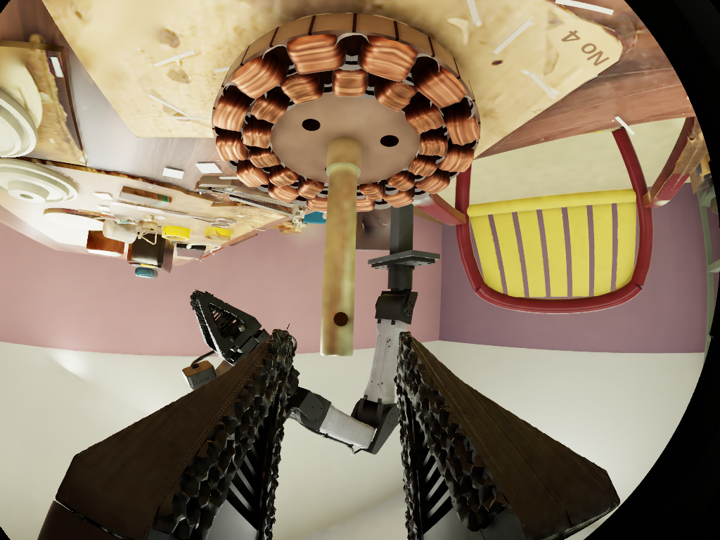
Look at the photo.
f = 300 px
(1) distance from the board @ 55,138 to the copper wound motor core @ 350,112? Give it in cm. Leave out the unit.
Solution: 23.2
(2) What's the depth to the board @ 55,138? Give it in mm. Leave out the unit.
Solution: 133
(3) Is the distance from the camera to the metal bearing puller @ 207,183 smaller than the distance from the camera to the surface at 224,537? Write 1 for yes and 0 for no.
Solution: 0
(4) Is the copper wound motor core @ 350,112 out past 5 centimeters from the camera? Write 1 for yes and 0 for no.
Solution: 1
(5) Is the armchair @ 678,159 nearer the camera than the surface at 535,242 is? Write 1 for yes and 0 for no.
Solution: 1
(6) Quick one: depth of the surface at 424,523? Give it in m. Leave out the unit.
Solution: 0.061
